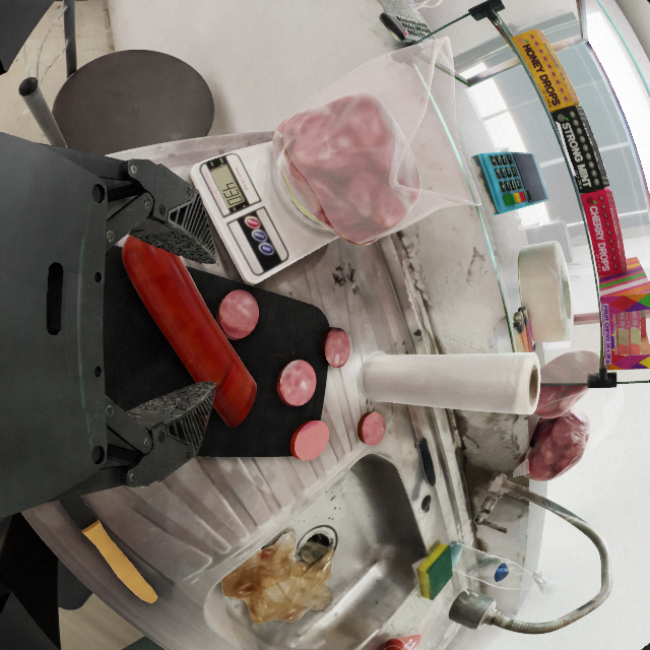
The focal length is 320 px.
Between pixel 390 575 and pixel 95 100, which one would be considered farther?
pixel 390 575

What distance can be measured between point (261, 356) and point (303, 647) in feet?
1.953

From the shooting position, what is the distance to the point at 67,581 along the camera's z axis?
533 mm

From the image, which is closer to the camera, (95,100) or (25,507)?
(25,507)

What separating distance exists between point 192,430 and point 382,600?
0.625 m

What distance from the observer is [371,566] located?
1.824ft

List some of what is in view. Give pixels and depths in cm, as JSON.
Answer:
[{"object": "red sausage log", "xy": [166, 295], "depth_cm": 22.5}, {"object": "steel sink basin", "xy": [382, 580], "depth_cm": 52.3}, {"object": "dark stool", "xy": [125, 113], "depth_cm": 42.4}]

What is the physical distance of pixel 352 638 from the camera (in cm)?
40.8

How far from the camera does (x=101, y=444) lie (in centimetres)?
6.8

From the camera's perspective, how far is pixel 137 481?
0.320 feet

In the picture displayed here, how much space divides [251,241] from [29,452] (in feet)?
0.937

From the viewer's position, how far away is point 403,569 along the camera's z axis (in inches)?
20.89

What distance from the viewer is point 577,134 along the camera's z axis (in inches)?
9.47

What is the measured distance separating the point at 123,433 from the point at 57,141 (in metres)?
0.480

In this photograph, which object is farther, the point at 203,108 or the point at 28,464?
the point at 203,108

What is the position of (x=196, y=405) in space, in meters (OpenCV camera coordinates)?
(-0.065, 0.041, 0.151)

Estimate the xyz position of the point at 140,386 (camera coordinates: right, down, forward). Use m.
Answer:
(-0.158, 0.053, 0.243)

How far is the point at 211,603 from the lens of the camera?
0.319 metres
